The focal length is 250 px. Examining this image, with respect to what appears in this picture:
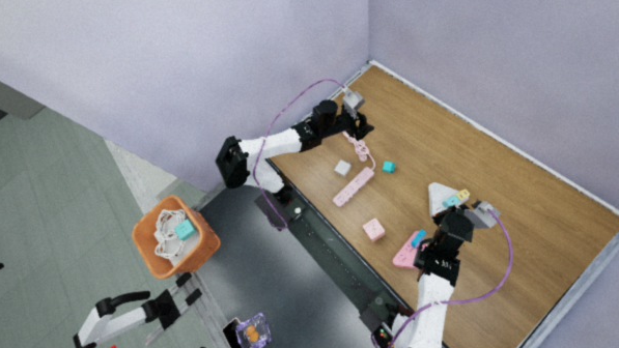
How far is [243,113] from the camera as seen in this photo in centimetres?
101.9

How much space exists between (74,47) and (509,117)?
1304mm

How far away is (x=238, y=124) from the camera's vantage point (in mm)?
1045

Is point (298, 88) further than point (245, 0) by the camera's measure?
Yes

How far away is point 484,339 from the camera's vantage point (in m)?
0.768

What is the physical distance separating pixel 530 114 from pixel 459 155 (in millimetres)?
249

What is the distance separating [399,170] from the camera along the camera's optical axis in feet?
3.400

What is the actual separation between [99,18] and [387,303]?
1081 millimetres

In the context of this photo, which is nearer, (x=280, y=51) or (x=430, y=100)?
(x=280, y=51)

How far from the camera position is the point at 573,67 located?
66.6cm

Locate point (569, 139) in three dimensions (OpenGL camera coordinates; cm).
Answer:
(83.4, 11.1, -80.3)

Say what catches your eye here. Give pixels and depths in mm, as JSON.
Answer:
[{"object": "long pink power strip", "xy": [367, 171], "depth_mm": 1037}, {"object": "snack", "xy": [247, 330], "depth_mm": 888}, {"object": "pink cube", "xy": [378, 230], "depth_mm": 903}]

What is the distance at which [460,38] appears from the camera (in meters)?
0.854

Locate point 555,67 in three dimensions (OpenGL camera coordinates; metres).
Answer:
(0.682, 0.294, -0.699)

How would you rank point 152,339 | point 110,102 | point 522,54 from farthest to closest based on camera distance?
point 152,339
point 522,54
point 110,102

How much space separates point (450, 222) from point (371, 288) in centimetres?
44.6

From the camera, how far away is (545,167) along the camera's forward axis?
0.915 metres

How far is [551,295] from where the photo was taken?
0.775 m
